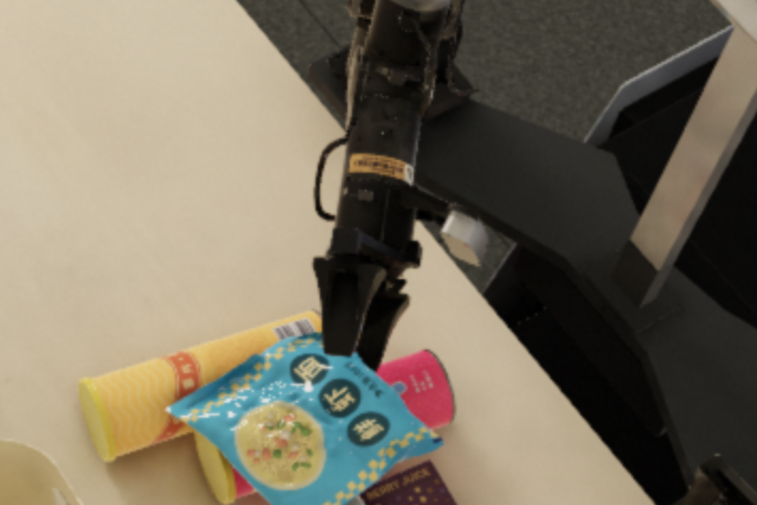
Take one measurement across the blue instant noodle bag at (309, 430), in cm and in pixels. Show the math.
Physical span ≈ 14.5 cm
Endpoints: (246, 360), (364, 490)
Span in the image = √((364 - 246)² + (490 - 360)²) = 176 px
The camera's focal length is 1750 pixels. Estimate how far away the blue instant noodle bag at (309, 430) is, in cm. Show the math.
Distance from the camera = focal length × physical span / span in the image = 1750 × 14.5 / 176 = 144.2 cm
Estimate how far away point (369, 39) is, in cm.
136.5
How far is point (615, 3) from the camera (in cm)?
277.5
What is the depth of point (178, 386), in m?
1.408
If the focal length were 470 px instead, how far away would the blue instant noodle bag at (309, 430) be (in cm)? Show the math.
Distance from the camera = focal length × physical span / span in the image = 470 × 14.5 / 176 = 38.7 cm
